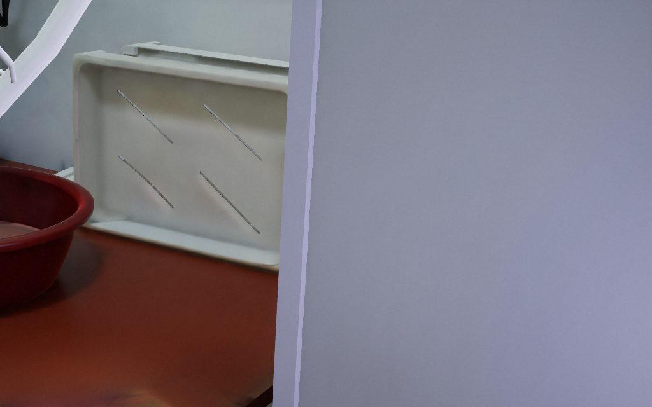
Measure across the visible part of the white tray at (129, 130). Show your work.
Real size ≈ 30.0 cm
Edge pixels: (163, 248), (190, 64)
Size in the image = √((190 - 163)² + (248 - 64)²) = 186 px
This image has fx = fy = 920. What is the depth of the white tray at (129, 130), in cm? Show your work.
Distance = focal length × real size / size in the image = 920 × 30.0 / 186 = 148.4 cm
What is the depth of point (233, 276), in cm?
137.1
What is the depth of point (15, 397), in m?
1.002
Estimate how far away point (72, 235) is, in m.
1.278
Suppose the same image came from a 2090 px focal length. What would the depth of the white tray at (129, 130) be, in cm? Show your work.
Distance = focal length × real size / size in the image = 2090 × 30.0 / 186 = 337.1 cm
